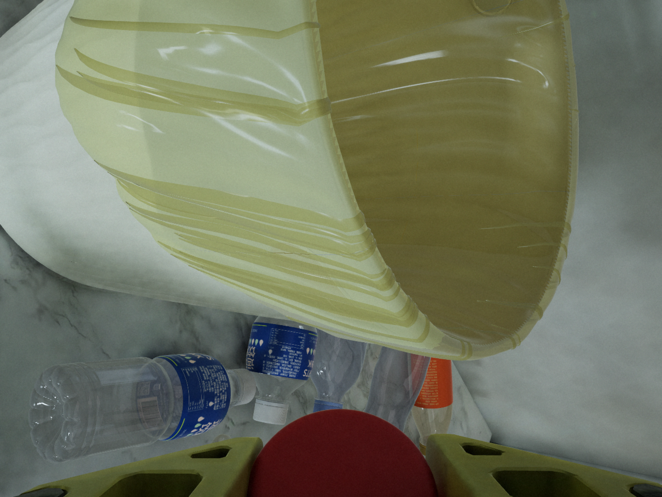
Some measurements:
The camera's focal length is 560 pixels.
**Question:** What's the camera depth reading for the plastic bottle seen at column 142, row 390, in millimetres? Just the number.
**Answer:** 383

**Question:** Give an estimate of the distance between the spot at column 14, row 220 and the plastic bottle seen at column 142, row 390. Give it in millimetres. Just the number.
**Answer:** 138

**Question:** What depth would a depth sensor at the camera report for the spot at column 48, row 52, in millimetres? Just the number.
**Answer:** 270

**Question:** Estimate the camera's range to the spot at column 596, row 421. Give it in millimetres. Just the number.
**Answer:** 830

